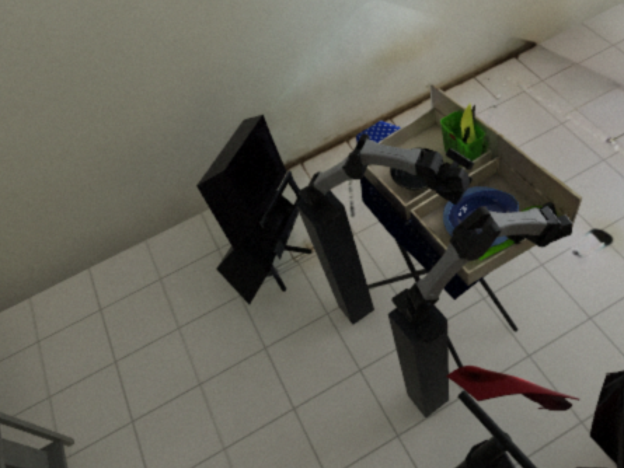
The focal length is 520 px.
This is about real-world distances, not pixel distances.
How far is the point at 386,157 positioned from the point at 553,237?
55.2cm

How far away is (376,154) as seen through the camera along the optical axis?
1.581 m

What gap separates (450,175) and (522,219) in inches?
10.01

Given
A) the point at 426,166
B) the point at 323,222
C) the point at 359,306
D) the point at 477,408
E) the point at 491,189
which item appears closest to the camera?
the point at 477,408

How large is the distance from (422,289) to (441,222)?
15.82 inches

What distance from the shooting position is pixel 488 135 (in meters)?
1.830

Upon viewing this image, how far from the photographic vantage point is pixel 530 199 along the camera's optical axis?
1791 millimetres

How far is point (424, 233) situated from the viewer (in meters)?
1.797

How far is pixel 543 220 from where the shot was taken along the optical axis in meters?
1.390

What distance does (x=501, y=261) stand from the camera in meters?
1.663

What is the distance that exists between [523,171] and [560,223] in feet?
1.288

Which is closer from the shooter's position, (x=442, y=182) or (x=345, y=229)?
(x=442, y=182)

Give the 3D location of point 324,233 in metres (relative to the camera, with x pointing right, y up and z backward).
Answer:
(0.052, 0.003, -2.034)

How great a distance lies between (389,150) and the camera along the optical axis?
1.573m

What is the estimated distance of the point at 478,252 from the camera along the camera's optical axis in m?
1.368

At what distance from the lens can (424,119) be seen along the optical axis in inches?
81.19

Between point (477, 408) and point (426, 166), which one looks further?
point (426, 166)

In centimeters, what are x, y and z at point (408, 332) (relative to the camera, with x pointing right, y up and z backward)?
(31.3, -31.8, -163.7)

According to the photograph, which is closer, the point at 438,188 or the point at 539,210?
the point at 539,210

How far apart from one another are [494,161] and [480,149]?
7.4 centimetres

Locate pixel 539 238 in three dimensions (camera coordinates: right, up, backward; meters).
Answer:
(0.671, -0.013, -1.472)

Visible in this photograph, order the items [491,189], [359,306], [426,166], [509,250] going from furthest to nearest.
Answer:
[359,306] > [491,189] > [509,250] > [426,166]

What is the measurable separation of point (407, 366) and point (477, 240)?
31.07 inches
